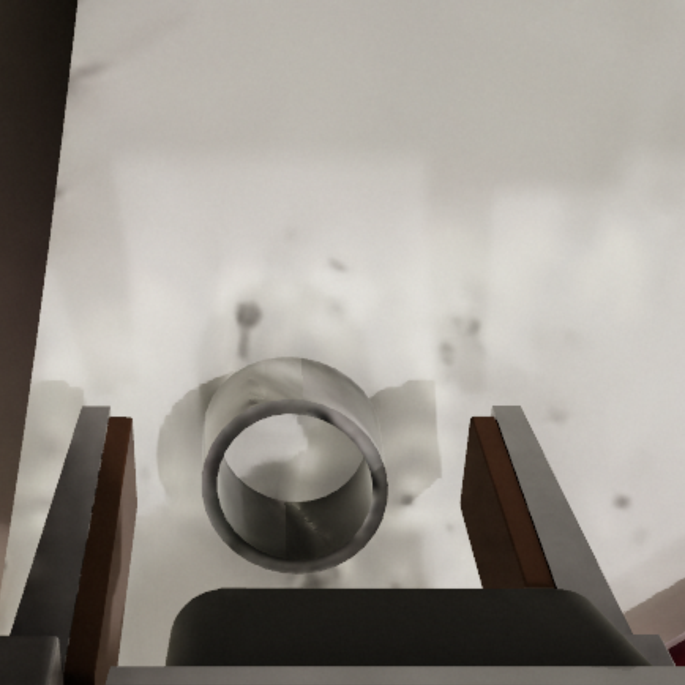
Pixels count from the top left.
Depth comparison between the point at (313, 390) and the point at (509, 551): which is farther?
the point at (313, 390)
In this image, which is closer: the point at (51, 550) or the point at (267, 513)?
the point at (51, 550)
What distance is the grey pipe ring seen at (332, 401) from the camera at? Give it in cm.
15.5cm
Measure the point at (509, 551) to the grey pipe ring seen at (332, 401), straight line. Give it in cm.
3.6cm
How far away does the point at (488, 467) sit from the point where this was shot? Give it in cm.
14.1cm
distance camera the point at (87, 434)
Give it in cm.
14.2cm
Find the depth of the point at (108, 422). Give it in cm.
14.5cm
